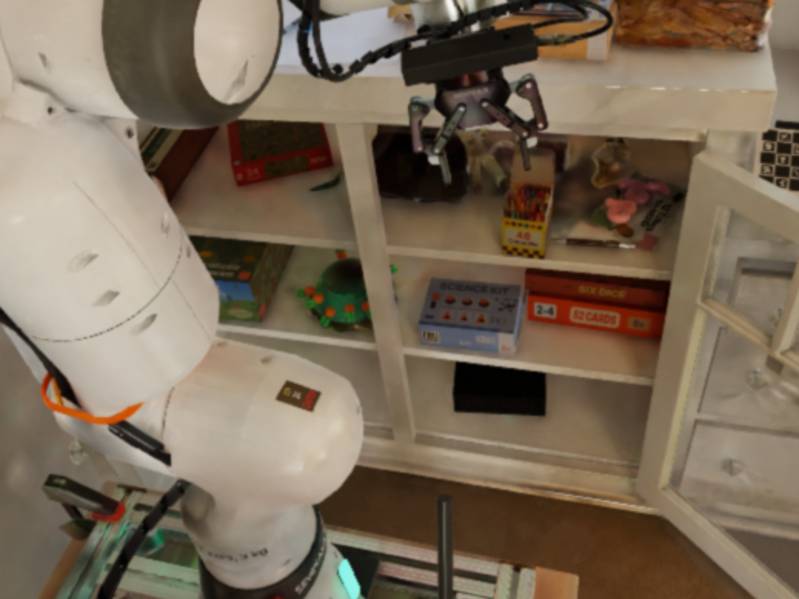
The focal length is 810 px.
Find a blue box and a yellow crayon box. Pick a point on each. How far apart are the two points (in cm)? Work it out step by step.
Blue box: at (471, 322), depth ~ 159.2 cm
Yellow crayon box: at (528, 196), depth ~ 135.0 cm
Gap in the image plane ~ 24.8 cm
Depth gap = 159.2 - 135.0 = 24.2 cm
Straight-line distance = sqrt(gap in the image plane**2 + depth gap**2) = sqrt(24.8**2 + 24.2**2) = 34.7 cm
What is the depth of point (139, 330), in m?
0.460
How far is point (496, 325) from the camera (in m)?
1.579
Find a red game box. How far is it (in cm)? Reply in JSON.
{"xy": [636, 317], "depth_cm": 156.6}
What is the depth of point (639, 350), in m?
1.574
